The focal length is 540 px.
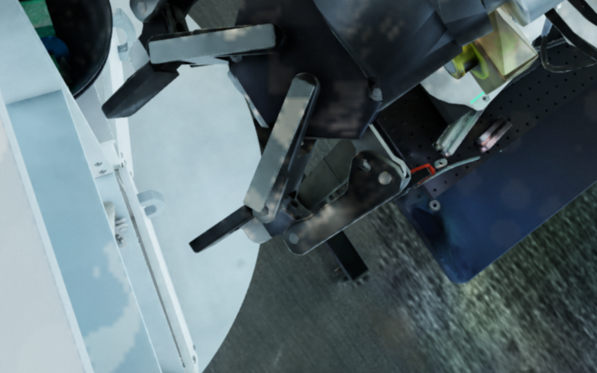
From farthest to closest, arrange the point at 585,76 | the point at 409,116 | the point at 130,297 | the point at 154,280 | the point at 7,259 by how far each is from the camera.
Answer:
the point at 585,76, the point at 409,116, the point at 154,280, the point at 130,297, the point at 7,259

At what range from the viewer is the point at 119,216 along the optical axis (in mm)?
590

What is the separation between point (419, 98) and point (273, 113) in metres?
0.76

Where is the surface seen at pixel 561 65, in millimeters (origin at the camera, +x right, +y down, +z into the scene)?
(502, -231, 1022)

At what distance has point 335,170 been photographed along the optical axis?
1.31m

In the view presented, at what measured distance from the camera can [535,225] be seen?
0.95 meters

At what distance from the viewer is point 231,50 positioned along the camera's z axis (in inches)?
8.84

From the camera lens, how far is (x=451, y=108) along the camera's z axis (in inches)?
36.05

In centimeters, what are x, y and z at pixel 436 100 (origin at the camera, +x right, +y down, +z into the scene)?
(23.8, -14.9, 92.3)

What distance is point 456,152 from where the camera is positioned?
37.10 inches

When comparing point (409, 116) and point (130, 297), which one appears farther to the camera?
point (409, 116)

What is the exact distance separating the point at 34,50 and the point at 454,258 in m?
0.76

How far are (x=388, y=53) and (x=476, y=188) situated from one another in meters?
0.80

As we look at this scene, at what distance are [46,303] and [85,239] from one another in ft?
0.74

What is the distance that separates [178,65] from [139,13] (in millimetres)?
30

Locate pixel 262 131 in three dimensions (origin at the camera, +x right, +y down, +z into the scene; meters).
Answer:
(-0.114, -0.174, 1.695)

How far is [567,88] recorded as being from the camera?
1.01m

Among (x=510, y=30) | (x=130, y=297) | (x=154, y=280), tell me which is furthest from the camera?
(x=154, y=280)

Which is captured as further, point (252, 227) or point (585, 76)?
point (585, 76)

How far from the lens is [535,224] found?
95.3cm

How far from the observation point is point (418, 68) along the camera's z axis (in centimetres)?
21.0

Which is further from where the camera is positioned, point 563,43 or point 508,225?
point 563,43

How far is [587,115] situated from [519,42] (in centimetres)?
88.6
